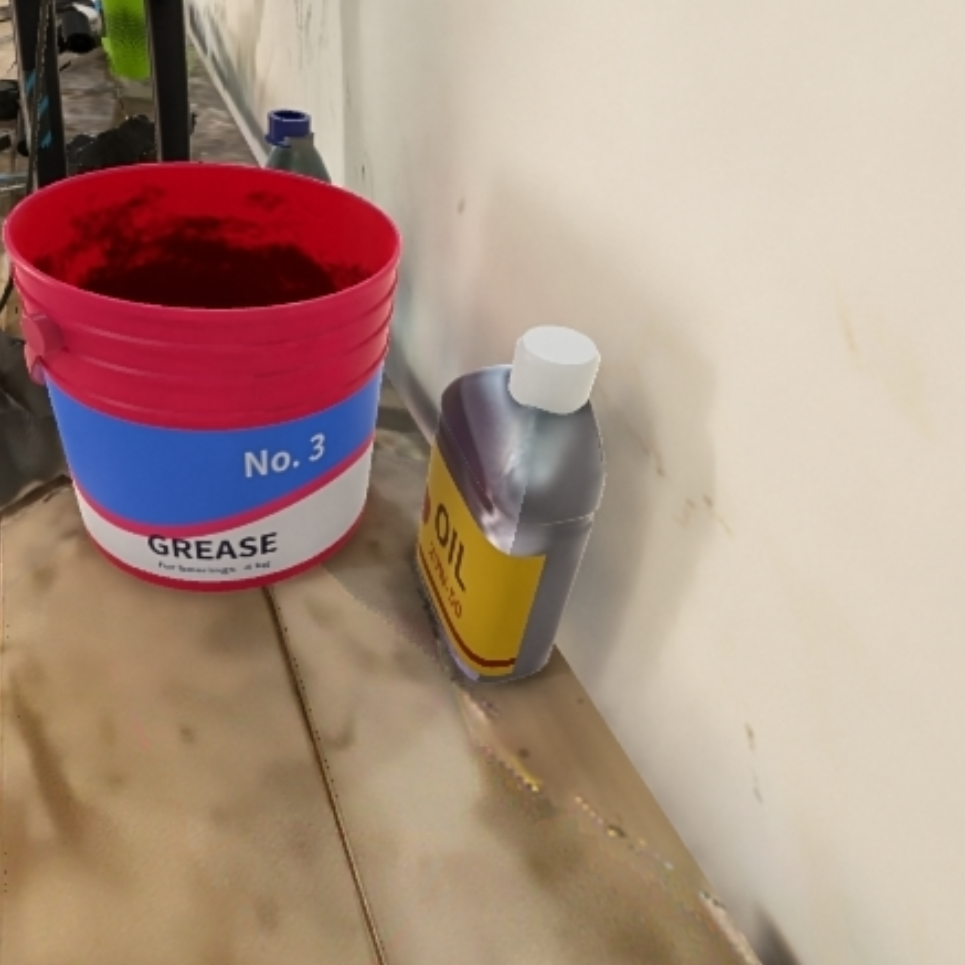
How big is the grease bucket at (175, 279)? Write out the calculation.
True size ≈ 26.7 cm
Opposite edges: (202, 163), (202, 591)
Size in the image = 591 − 163 = 428 px
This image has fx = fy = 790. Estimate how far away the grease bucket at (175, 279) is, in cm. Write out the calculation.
Depth = focal length × true size ÷ size in the image = 790 × 26.7 ÷ 428 = 49.3 cm
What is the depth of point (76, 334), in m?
0.369
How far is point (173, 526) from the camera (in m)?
0.433
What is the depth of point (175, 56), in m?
0.736
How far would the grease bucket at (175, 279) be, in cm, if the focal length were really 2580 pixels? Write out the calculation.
Depth = focal length × true size ÷ size in the image = 2580 × 26.7 ÷ 428 = 160.9 cm
